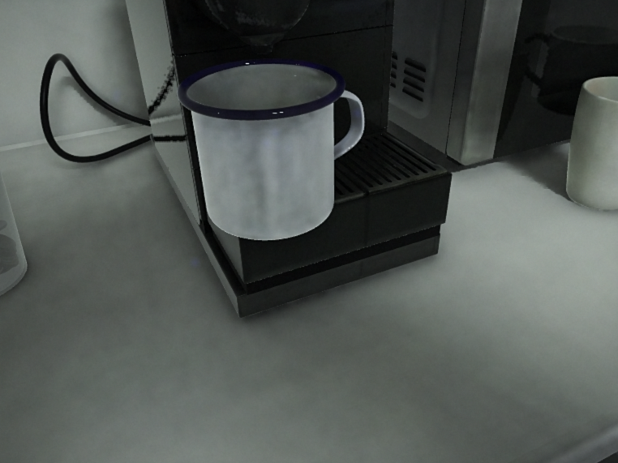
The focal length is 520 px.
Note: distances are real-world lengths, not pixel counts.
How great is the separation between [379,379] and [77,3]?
0.52m

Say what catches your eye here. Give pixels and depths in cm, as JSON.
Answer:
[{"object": "white mug", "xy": [263, 195], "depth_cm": 28.5}, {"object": "black power cable", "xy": [55, 147], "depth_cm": 51.9}]

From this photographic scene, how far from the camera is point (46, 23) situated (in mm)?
576

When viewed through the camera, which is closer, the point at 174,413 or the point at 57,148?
the point at 174,413

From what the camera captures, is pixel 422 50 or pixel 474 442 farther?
pixel 422 50

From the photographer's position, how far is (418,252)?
0.41 meters

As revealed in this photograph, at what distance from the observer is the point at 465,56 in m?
0.46

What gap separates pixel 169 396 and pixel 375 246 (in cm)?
17.2

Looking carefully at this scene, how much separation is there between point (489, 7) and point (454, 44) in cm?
4.7

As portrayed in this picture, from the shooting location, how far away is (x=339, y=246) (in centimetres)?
36.0

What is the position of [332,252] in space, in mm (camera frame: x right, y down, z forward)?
(16, 14, 360)

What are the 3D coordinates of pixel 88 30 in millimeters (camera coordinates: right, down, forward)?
(-251, -229, 596)

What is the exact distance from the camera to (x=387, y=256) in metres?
0.39

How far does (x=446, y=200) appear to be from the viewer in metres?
0.38

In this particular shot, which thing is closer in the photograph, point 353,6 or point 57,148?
point 353,6

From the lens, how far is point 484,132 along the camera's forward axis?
0.50 m

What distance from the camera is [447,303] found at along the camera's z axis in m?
0.37

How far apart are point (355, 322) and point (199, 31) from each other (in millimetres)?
218
